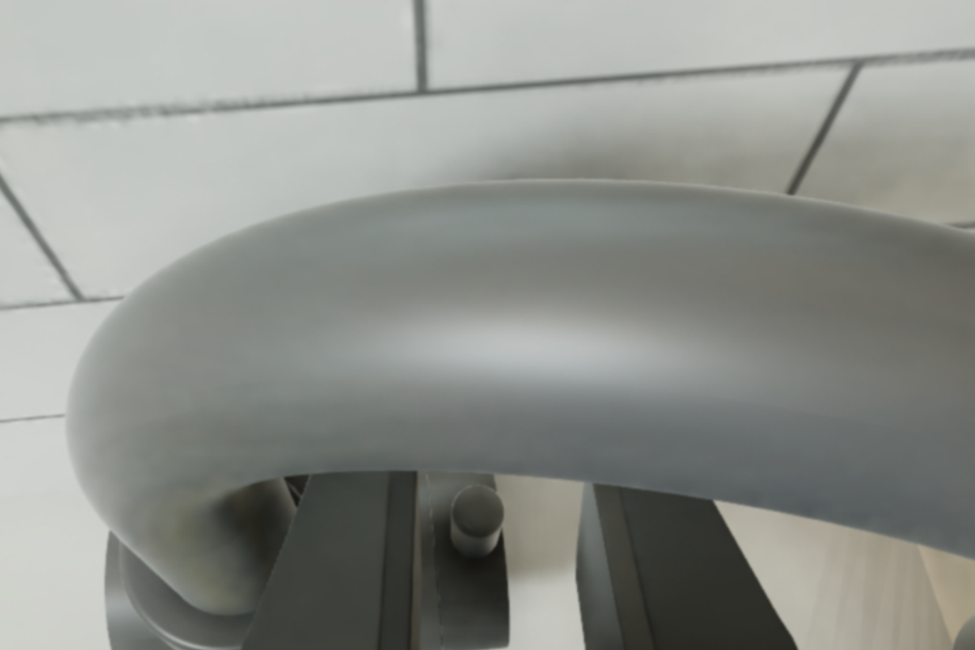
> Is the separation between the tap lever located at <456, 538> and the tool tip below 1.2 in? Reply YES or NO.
YES
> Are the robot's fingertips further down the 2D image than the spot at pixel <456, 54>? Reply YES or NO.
YES
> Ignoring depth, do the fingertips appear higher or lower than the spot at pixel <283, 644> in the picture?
higher
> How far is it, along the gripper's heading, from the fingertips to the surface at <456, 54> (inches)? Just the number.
0.5
